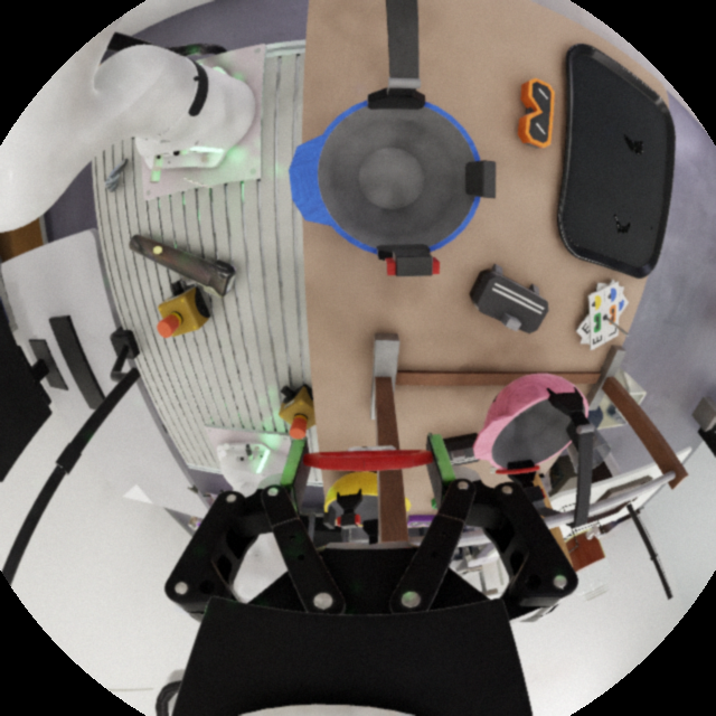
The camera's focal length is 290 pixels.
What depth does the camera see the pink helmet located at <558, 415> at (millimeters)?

359

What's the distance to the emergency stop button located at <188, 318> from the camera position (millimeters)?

459

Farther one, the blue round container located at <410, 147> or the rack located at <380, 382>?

rack

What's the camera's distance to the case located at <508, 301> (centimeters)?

32.9

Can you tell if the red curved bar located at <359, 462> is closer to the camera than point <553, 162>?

yep

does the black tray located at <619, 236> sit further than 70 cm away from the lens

nope

